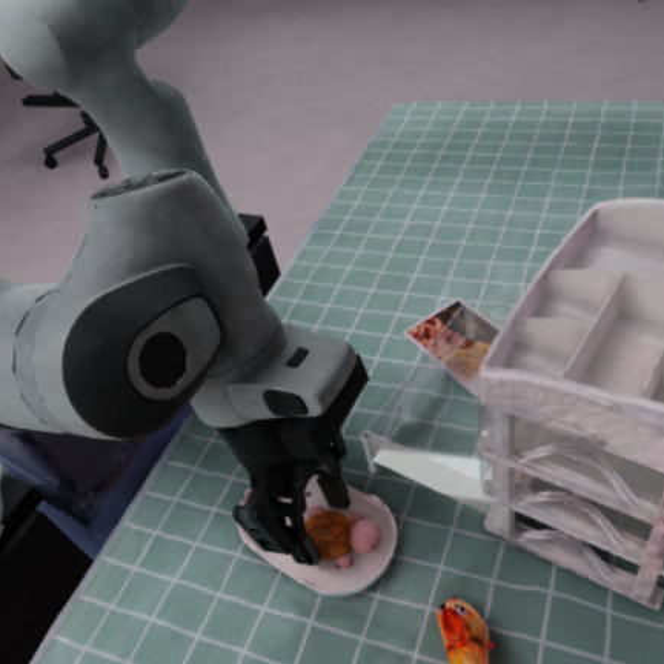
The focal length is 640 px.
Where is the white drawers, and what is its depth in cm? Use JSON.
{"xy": [634, 335], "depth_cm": 46.3}
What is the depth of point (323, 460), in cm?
55.5
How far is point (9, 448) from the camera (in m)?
0.793
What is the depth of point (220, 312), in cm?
40.2
